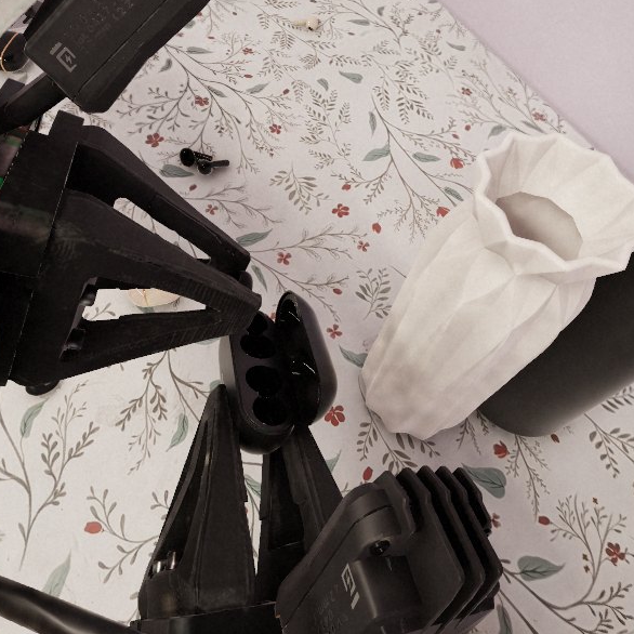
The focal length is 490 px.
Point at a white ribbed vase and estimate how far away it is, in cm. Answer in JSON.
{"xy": [443, 358], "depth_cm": 25.7}
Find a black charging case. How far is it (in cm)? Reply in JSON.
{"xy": [280, 352], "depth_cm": 21.3}
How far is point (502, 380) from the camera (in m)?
0.26
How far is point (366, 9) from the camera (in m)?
0.68
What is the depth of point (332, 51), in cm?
62.1
